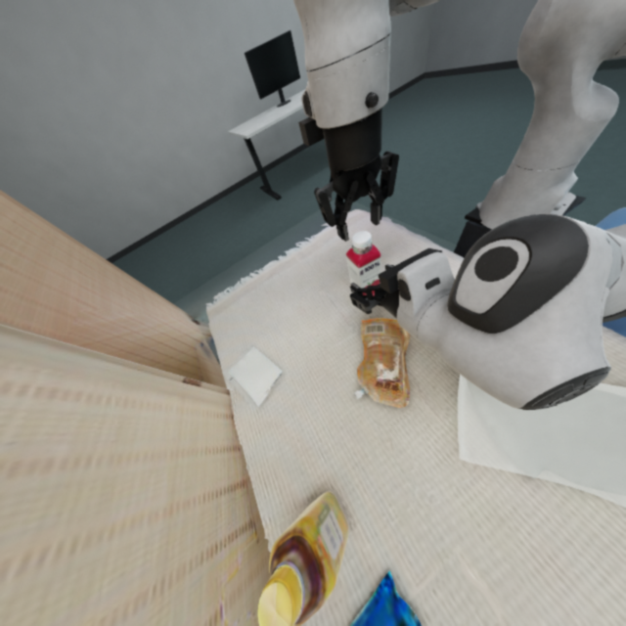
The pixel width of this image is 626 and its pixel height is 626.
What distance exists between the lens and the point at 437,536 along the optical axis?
27.3cm

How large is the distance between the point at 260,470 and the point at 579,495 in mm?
488

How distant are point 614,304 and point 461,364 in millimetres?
135

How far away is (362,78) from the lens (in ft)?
0.615

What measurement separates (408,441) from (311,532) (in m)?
0.221

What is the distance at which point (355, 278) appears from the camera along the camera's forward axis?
0.456 metres

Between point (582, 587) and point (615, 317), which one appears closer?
point (615, 317)

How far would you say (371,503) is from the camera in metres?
0.309

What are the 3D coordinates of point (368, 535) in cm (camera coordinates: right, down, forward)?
(8.5, 34.4, 29.1)

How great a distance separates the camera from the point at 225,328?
60.4 centimetres

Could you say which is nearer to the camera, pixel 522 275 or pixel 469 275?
pixel 522 275

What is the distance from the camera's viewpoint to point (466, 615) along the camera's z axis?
0.235 meters

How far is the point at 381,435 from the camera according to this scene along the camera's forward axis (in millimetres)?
352

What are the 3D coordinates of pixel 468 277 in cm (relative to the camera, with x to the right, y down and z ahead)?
(16.0, -3.7, 19.4)

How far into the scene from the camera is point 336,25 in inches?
6.50

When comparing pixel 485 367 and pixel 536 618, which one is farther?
pixel 536 618

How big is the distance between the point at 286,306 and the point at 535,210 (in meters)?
0.678
